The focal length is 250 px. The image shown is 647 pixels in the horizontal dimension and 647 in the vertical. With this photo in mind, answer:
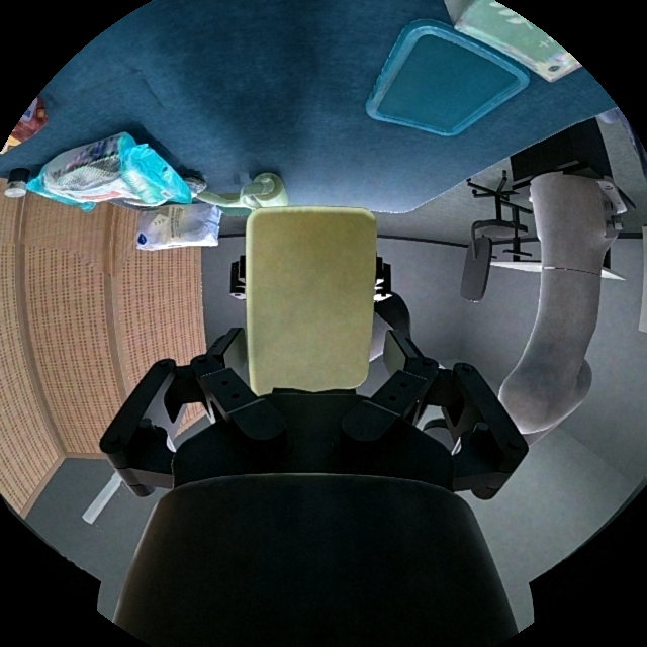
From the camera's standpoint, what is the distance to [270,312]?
13.5 cm

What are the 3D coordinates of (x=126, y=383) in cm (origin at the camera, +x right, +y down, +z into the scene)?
(-79.0, 24.2, 77.8)

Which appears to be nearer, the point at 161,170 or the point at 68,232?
the point at 161,170

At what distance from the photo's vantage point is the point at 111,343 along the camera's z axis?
28.36 inches

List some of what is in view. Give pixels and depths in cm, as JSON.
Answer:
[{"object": "light green lint roller", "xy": [265, 183], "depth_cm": 36.3}]

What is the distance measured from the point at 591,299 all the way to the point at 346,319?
370mm

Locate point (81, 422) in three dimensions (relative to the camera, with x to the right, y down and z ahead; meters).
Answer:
(-1.059, 0.431, 0.676)

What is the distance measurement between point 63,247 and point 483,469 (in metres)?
1.193

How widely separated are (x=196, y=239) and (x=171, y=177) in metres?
0.247

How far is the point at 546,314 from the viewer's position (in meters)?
0.269

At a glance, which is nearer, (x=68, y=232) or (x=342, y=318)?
(x=342, y=318)

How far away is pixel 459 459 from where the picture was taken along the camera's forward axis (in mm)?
63

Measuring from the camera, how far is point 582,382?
9.53 inches

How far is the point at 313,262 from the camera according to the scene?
0.131 m

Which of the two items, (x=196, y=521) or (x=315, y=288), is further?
(x=315, y=288)

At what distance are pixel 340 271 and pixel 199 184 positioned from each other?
0.351 metres

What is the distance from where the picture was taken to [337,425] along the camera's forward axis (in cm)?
7.3

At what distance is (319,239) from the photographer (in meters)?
0.128
